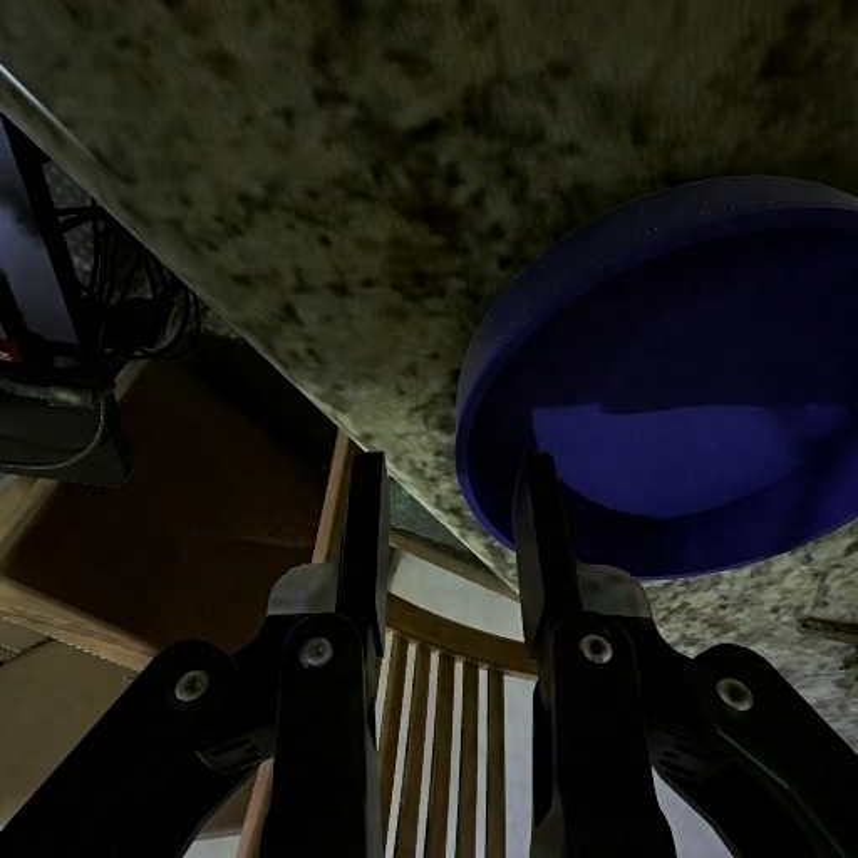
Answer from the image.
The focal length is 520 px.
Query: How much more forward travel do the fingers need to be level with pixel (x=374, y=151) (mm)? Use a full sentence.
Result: The approach-axis offset between the TCP and pixel (x=374, y=151) is 33 millimetres.
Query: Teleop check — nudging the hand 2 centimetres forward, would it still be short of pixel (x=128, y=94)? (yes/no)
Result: Yes.
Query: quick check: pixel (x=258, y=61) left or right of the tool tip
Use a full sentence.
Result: The side of the gripper that pixel (x=258, y=61) is on is the left.
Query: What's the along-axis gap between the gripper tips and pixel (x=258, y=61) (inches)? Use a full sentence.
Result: The remaining forward travel before the fingers are even with pixel (x=258, y=61) is 1.3 inches.
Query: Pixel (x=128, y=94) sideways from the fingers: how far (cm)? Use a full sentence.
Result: The left/right gap between the gripper fingers and pixel (x=128, y=94) measures 6.1 centimetres to the left.
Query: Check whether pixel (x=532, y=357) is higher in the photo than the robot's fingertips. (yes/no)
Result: Yes.
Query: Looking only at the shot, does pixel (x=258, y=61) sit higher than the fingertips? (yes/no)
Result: Yes.
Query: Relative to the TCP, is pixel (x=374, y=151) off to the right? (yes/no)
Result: No.
